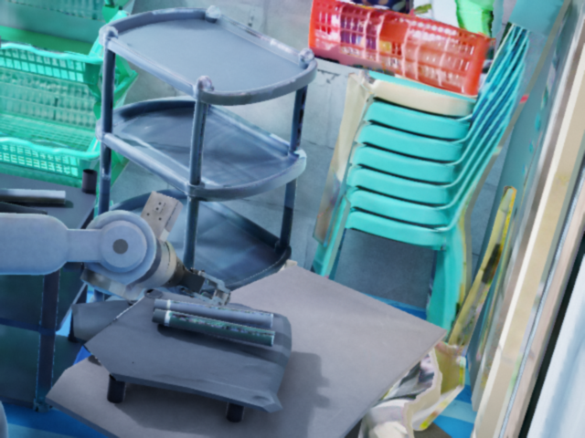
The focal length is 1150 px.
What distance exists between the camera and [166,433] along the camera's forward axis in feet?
5.80

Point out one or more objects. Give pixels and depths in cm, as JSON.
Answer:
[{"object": "grey tube", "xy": [15, 192], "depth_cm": 235.2}, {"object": "red crate", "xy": [340, 22], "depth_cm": 243.0}, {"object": "dark green tube", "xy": [242, 332], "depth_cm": 190.7}, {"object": "yellow broom", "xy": [450, 351], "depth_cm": 261.6}]

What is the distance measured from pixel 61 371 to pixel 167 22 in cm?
80.4

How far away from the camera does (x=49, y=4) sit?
287.2cm

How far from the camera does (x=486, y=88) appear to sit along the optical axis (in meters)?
2.38

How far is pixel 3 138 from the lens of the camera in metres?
2.68

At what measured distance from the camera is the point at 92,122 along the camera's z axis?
300.1 cm

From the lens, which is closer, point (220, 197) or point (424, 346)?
point (424, 346)

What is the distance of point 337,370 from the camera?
1998 mm

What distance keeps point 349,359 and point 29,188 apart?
82.8cm

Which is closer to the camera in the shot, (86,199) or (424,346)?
(424,346)

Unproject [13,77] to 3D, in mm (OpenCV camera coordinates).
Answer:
(-721, -367, 2981)

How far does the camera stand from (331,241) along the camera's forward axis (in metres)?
2.58

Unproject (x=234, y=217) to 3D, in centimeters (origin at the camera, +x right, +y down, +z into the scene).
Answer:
(-13.8, -0.3, 274.5)

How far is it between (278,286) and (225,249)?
0.44 meters

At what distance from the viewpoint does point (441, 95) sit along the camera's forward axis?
241.1cm

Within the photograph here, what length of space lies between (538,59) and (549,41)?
1.67 inches

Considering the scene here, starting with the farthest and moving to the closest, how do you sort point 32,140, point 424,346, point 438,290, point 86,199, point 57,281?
point 32,140, point 438,290, point 86,199, point 57,281, point 424,346
